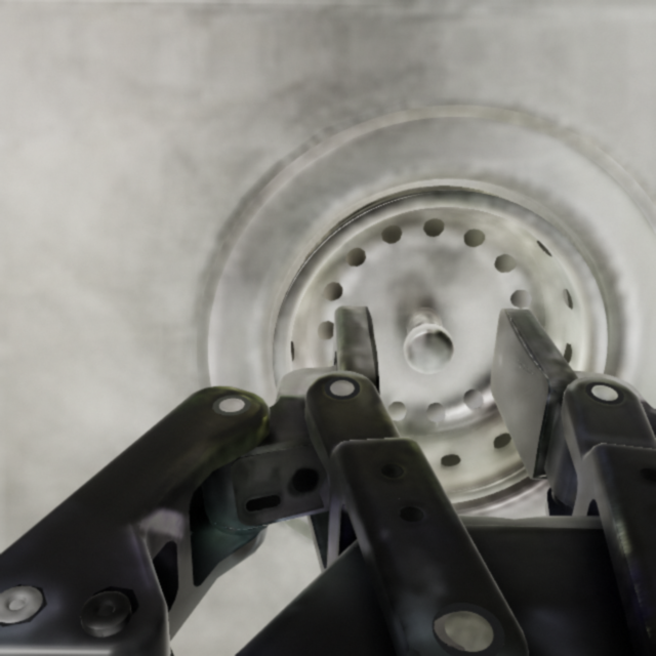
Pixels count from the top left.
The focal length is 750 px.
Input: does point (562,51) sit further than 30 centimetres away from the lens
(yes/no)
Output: no
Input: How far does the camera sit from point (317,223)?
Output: In camera coordinates, point (317,223) has a depth of 17.0 centimetres.
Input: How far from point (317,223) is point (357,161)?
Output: Going straight from point (357,161) to point (317,223) covers 1.7 centimetres.
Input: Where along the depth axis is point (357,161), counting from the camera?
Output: The estimated depth of point (357,161) from the camera is 16.5 centimetres.
